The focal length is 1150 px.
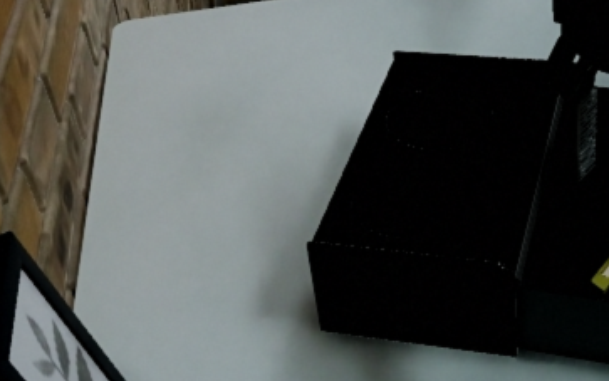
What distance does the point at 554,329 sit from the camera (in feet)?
2.485

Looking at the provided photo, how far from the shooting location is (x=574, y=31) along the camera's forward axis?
74.1 centimetres

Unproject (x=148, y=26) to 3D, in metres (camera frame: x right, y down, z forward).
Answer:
(-0.163, -0.172, 1.205)

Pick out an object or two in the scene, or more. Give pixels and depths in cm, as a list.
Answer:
- yellow utility knife [604,271]: 82.1 cm

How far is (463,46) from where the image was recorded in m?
1.099

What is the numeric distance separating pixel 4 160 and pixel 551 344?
38.4cm

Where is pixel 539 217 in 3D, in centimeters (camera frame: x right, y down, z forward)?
(17.9, 2.0, 87.8)

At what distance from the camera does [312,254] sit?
777 millimetres

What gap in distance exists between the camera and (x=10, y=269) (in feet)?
2.268

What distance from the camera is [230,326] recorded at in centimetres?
84.1

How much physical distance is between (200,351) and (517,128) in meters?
0.288

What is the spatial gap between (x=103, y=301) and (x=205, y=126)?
228 mm

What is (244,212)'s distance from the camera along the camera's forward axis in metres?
0.942

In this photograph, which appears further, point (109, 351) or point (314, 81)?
point (314, 81)

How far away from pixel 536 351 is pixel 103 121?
1.594 ft

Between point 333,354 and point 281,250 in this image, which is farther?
point 281,250

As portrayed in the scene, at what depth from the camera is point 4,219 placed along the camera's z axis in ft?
2.452

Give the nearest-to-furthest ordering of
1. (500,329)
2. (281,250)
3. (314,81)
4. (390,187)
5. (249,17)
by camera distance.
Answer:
(500,329) → (390,187) → (281,250) → (314,81) → (249,17)
